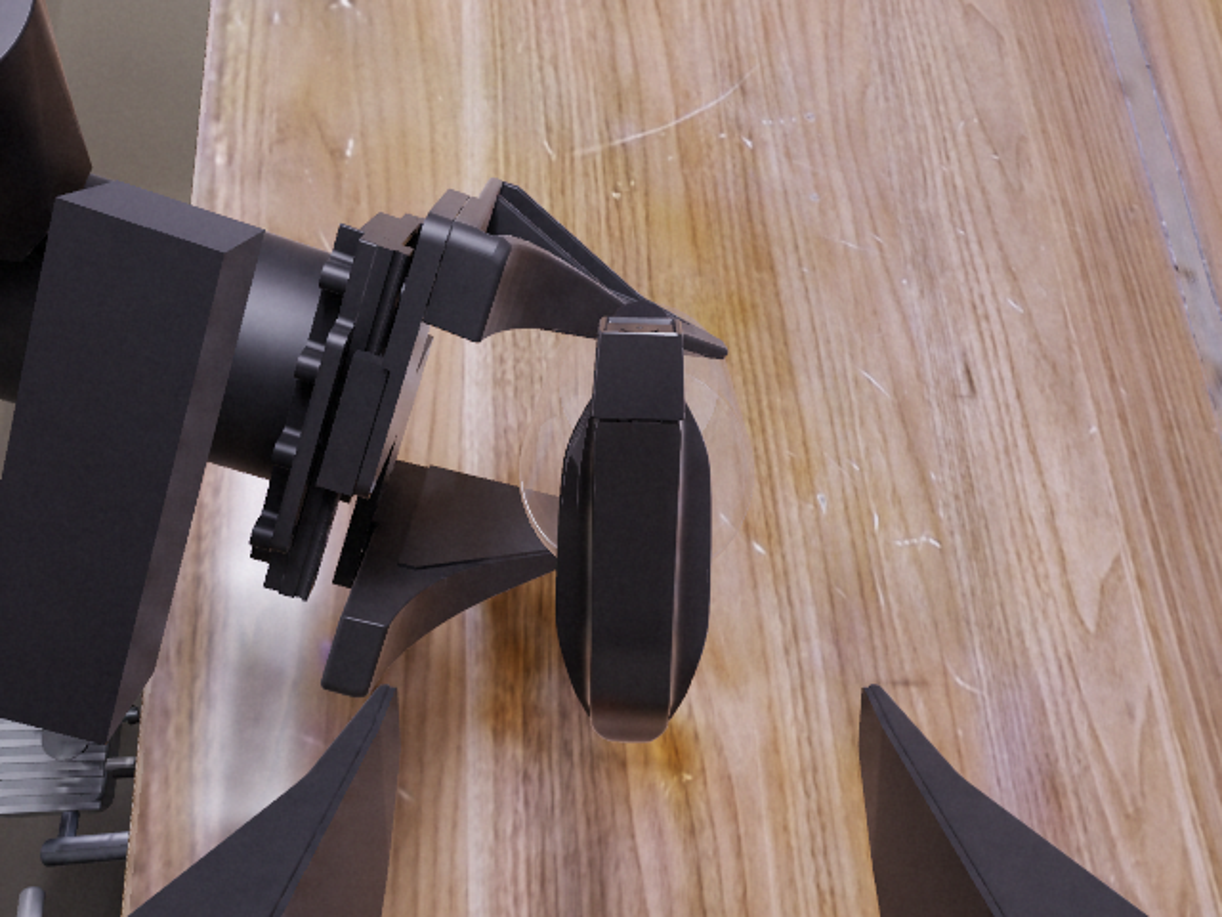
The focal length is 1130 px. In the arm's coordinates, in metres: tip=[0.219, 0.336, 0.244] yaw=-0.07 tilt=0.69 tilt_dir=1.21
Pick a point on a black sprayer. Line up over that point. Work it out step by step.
Black sprayer: at (648, 459)
Where the gripper would land: (468, 825)
Offset right in the image: about 0.002 m
Offset up in the image: about 0.043 m
Image right, in the arm's axes = (cos(yaw), sin(yaw)) = (cos(-0.07), sin(-0.07)) = (0.998, -0.070)
Image up, in the arm's axes = (-sin(yaw), cos(yaw)) = (0.070, 0.998)
Move = offset right * image right + offset up * image up = 0.002 * (0.998, -0.070) + 0.043 * (0.070, 0.998) = (0.005, 0.043) m
Goal = tip + move = (0.219, 0.336) + (0.005, 0.043) = (0.224, 0.379) m
Length of the move = sqrt(0.005^2 + 0.043^2) = 0.043 m
Lined up before the move (within 0.02 m)? 0.043 >= 0.02, so no
